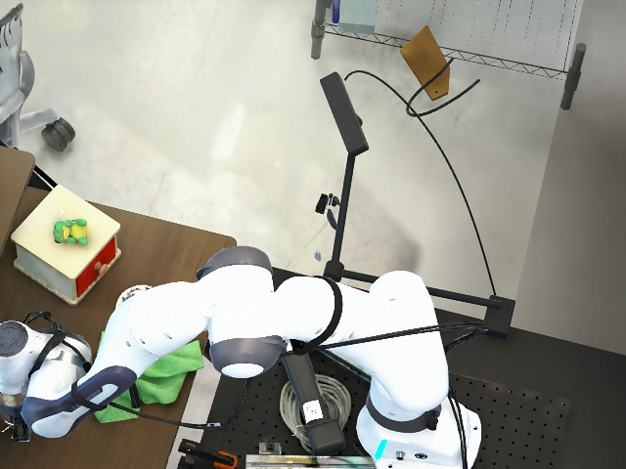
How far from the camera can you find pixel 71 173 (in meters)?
5.65

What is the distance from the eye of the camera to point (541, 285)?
5.57 meters

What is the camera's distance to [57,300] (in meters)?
4.68

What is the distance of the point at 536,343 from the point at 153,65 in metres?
1.53

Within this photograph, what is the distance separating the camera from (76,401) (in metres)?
4.11

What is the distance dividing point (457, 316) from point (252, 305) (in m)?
0.78

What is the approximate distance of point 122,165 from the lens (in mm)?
5665

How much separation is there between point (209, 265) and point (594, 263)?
1.78 meters

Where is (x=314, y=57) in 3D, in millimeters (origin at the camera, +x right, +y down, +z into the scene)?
(3, -418, 5834)

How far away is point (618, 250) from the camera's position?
562.7cm

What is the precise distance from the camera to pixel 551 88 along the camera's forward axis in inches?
229.96

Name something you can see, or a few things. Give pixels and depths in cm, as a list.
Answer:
- wooden box (70, 270): 458.8 cm

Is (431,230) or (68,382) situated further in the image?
(431,230)

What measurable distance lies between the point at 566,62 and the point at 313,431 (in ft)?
5.67

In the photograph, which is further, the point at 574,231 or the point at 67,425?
the point at 574,231

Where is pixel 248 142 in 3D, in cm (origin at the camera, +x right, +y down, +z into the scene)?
(-14.8, -21.3, 571.7)

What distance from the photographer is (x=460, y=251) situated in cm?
560.2

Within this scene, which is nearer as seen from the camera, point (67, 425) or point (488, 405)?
point (67, 425)
